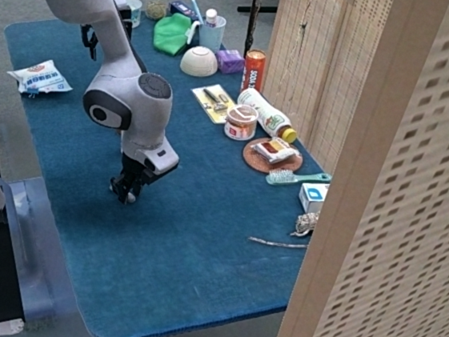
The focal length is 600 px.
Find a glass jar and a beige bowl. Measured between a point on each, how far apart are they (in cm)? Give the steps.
Glass jar: pixel (157, 8), depth ~ 213.1 cm
Beige bowl: pixel (197, 66), depth ~ 187.8 cm
Offset in the image plane ~ 30.1 cm
Depth offset = 213.1 - 187.8 = 25.3 cm
Straight-line distance = sqrt(offset in the image plane**2 + depth offset**2) = sqrt(30.1**2 + 25.3**2) = 39.3 cm
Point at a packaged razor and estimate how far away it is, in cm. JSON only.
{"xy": [221, 100], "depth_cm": 179.2}
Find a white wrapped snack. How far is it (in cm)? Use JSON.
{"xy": [283, 150], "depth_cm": 156.9}
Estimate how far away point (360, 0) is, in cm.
222.5
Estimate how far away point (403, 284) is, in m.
0.639
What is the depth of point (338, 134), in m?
2.503
